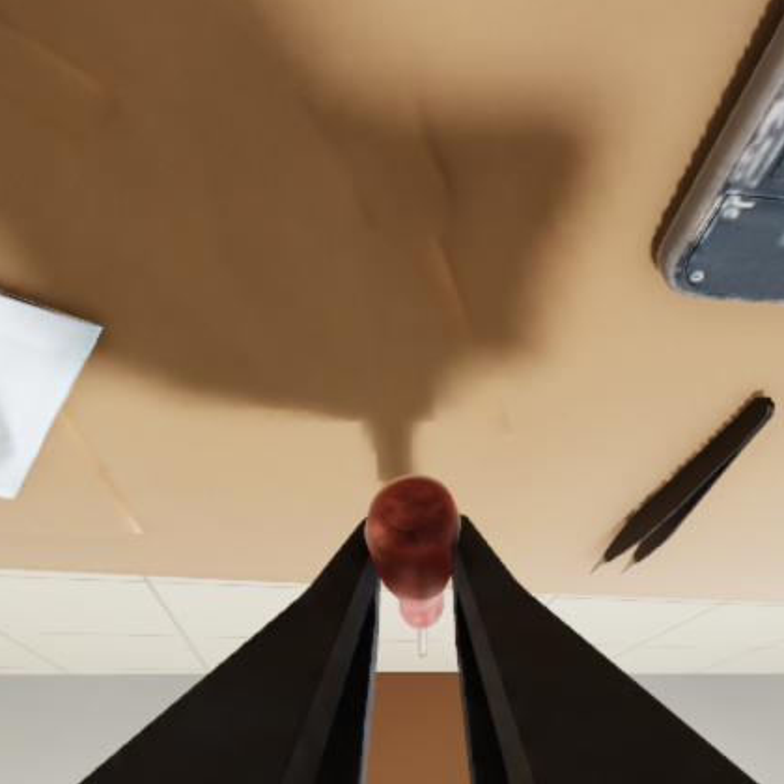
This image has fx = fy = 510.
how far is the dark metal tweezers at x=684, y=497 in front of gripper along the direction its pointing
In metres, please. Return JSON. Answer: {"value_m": 0.038}
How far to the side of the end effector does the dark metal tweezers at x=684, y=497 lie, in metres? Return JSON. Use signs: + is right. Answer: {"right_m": 0.083}
